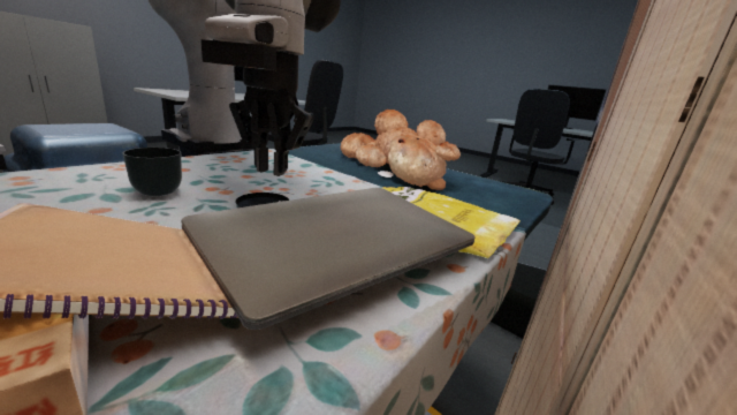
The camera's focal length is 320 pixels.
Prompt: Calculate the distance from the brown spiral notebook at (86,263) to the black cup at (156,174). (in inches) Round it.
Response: 11 inches

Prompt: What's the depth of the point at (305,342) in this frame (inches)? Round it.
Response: 10 inches

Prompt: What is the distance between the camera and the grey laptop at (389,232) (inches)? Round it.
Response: 15 inches

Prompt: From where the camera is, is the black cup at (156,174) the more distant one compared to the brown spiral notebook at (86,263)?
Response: Yes

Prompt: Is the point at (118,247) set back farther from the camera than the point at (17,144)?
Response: No

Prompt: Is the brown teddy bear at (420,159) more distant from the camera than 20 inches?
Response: Yes

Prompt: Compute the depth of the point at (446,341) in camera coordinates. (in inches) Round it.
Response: 13 inches

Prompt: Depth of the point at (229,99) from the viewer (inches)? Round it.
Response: 34 inches

